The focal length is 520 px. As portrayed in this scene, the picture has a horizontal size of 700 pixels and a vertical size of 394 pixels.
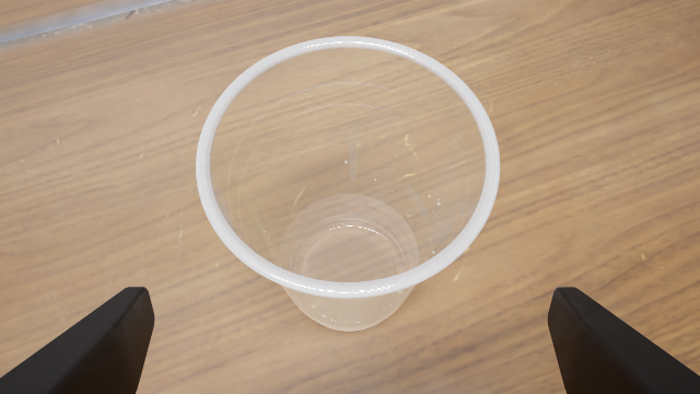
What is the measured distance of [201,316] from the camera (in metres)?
0.26

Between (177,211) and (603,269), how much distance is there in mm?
233

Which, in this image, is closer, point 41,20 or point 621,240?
point 621,240

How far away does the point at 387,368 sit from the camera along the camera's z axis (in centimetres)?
25.0

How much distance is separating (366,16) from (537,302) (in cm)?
21.8

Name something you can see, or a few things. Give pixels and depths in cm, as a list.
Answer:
- empty clear plastic cup [263, 136]: 19.8 cm

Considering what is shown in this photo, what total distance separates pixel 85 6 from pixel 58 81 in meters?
0.07

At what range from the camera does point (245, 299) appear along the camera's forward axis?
0.27m

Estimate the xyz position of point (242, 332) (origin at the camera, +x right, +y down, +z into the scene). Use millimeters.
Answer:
(-54, 68, 258)

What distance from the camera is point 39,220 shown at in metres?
0.29

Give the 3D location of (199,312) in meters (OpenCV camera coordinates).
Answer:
(-0.077, 0.059, 0.263)

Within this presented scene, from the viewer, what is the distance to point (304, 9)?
36.0 centimetres

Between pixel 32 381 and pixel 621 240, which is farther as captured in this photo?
pixel 621 240

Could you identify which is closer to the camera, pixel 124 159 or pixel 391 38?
pixel 124 159

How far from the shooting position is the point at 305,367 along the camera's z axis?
251 millimetres

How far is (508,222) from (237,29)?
0.22m

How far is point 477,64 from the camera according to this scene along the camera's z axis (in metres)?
0.34

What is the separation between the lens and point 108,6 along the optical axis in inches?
14.24
